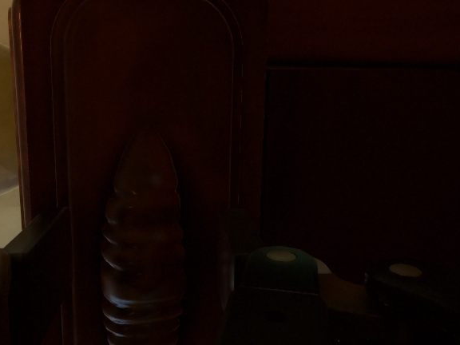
Sideways adjustment for the spot at pixel (450, 129)?

right 0.191 meters

How would the gripper need to translate, in its own coordinates, for its tips to touch the spot at pixel (74, 311)?

left 0.022 meters, down 0.025 meters, forward 0.010 meters

Tell me how far the end effector's fingertips are from the spot at pixel (386, 144).

roughly 0.235 meters

To point directly at the spot at pixel (450, 129), which way does the arm need to shift in the wrist camera view, upward or downward?

up

